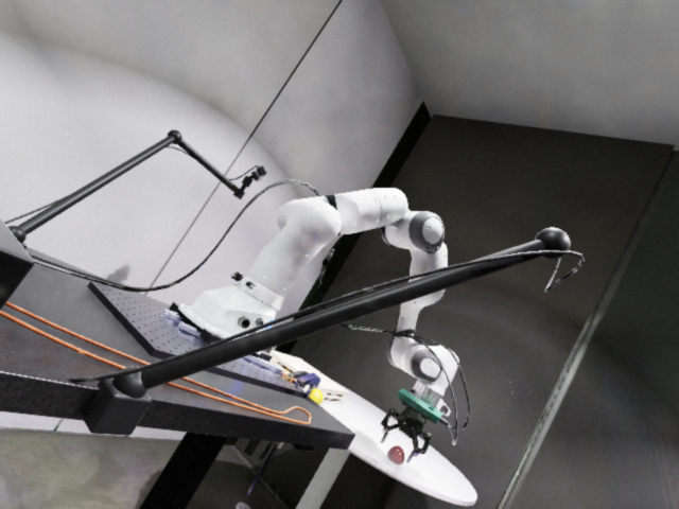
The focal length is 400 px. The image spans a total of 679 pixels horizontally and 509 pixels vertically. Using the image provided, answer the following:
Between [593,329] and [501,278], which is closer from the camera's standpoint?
[593,329]

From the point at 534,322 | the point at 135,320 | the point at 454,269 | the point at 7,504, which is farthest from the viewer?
the point at 534,322

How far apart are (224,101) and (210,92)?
73mm

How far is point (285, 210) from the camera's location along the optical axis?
1.031 meters

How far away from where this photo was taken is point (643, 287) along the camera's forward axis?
72.90 inches

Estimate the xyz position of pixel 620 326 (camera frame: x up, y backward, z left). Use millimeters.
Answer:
(-325, -1834, -1273)

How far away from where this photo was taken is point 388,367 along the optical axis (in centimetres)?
228.5

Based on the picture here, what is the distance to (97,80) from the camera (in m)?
1.412

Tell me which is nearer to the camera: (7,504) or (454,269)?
(454,269)

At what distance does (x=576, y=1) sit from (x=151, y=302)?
6.461 ft

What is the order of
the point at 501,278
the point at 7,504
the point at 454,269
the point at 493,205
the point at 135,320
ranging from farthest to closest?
the point at 493,205 > the point at 501,278 > the point at 7,504 > the point at 135,320 > the point at 454,269

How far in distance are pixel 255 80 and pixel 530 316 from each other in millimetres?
1753

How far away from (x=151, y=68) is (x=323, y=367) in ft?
5.932

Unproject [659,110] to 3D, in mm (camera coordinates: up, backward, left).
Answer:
(678, -1906, -1508)

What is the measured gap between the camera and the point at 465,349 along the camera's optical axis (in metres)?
2.119

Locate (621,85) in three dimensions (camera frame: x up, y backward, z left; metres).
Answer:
(0.793, -1.896, -1.321)

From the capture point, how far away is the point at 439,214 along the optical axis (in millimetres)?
2541

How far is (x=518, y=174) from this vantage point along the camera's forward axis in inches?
94.11

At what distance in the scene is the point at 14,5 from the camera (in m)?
1.202

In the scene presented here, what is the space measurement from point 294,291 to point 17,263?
6.995 ft

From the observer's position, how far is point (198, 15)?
62.29 inches

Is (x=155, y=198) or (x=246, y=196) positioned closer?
(x=155, y=198)

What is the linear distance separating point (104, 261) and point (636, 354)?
2284 millimetres
